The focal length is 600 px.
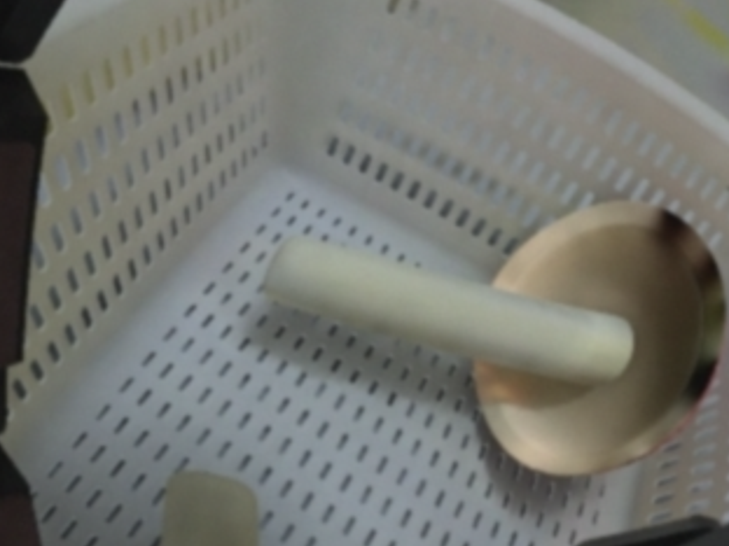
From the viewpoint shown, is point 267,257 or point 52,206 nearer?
point 52,206

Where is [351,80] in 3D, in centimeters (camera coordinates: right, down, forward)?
(-0.3, -7.6, 23.1)

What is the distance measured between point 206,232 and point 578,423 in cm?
15.0

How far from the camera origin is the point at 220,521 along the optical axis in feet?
0.36

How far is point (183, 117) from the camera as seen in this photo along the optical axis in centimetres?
17.8

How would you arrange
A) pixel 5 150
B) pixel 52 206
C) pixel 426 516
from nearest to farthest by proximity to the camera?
pixel 5 150
pixel 52 206
pixel 426 516

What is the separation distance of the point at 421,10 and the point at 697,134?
111 millimetres

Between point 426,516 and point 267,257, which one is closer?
point 426,516

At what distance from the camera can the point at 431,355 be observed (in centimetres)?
22.1

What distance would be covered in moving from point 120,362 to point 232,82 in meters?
0.10

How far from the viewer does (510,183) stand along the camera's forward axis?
0.23 m

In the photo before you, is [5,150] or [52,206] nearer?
[5,150]

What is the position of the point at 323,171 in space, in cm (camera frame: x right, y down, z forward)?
(-1.7, -4.3, 25.5)

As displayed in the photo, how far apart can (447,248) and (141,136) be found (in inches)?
5.43

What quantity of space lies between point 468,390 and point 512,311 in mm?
45

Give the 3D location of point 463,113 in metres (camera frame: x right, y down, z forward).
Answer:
(0.039, -0.061, 0.223)

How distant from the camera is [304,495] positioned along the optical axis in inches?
6.86

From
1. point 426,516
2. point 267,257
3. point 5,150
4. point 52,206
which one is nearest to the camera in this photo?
point 5,150

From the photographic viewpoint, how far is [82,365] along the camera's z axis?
0.561 ft

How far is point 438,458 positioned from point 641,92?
0.15 m

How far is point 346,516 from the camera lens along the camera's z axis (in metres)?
0.17

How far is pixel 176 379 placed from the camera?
0.18m

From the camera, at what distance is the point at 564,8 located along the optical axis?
45.4cm
